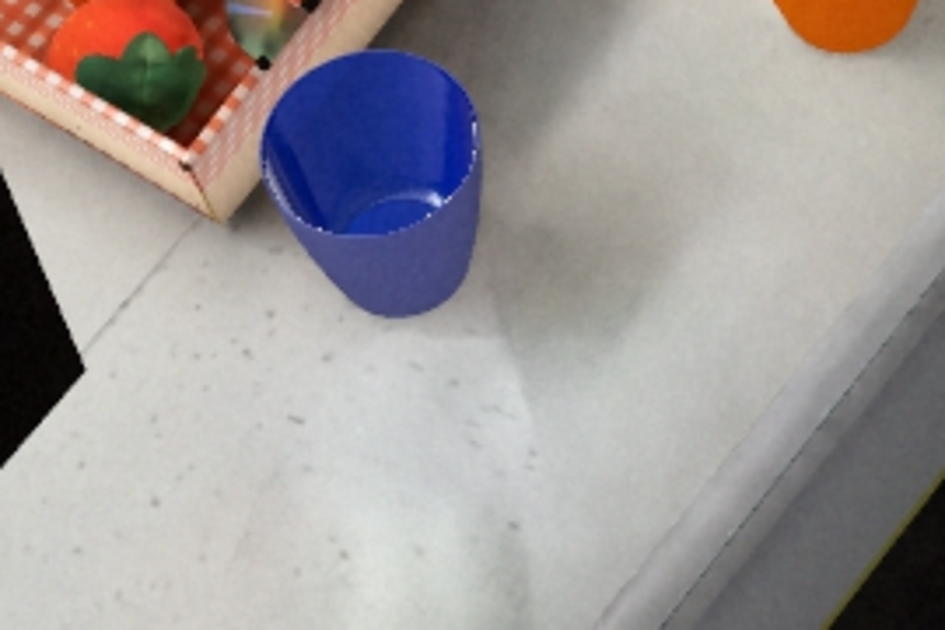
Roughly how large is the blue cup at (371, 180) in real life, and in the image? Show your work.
Real size ≈ 9.4 cm
Endpoints: (371, 49), (371, 311)
Size in pixels = 311 − 49 = 262 px
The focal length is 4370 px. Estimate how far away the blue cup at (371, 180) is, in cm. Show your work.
Distance = focal length × real size ÷ size in pixels = 4370 × 9.4 ÷ 262 = 156.8 cm
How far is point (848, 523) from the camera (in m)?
1.442
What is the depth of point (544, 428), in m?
1.527
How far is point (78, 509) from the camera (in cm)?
154.0
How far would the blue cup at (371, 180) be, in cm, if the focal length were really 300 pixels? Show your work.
Distance = focal length × real size ÷ size in pixels = 300 × 9.4 ÷ 262 = 10.8 cm
